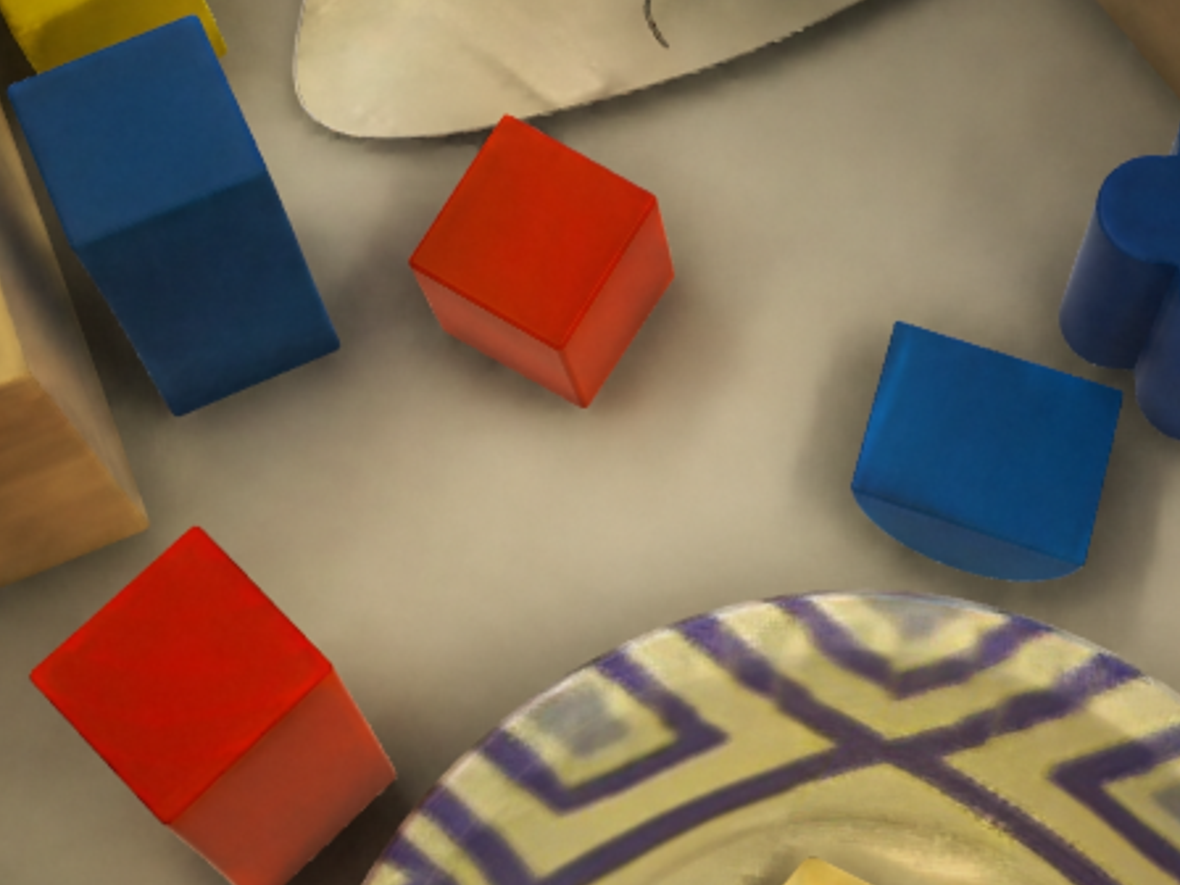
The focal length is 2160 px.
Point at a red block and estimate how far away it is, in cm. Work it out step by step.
Position in the image: (156, 709)
Edges: (137, 797), (307, 640)
Apparent size = √((307 − 137)² + (797 − 640)²) = 231 px
Real size ≈ 2.9 cm
Distance = focal length × real size / apparent size = 2160 × 2.9 / 231 = 27.1 cm
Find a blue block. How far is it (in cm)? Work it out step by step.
Position in the image: (164, 196)
Edges: (79, 258), (271, 177)
Apparent size = √((271 − 79)² + (258 − 177)²) = 208 px
Real size ≈ 2.9 cm
Distance = focal length × real size / apparent size = 2160 × 2.9 / 208 = 30.1 cm
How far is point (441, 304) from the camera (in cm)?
34.6
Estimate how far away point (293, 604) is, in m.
0.346
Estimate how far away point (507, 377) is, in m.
0.360
